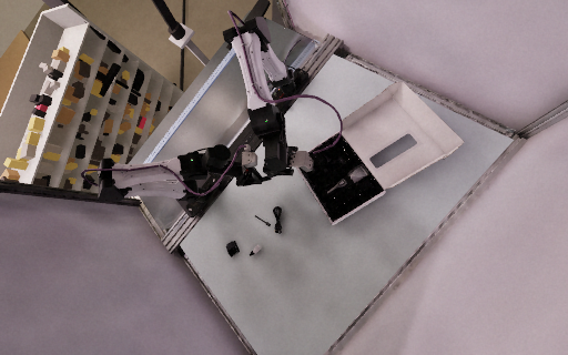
> Estimate depth: the black plastic tray at pixel (325, 161). Measure in centimetres.
roughly 82.2 centimeters
> Say how far point (246, 38) is from the black plastic tray at pixel (325, 161). Measure in centimetres.
roughly 46.5 centimeters
> Estimate the camera's range to the white cardboard box at pixel (407, 140). Measure in centimetres.
roughly 73.5 centimeters
> how far between point (315, 336) and the white cardboard box at pixel (407, 140)
Measure in centimetres.
roughly 73.0 centimeters
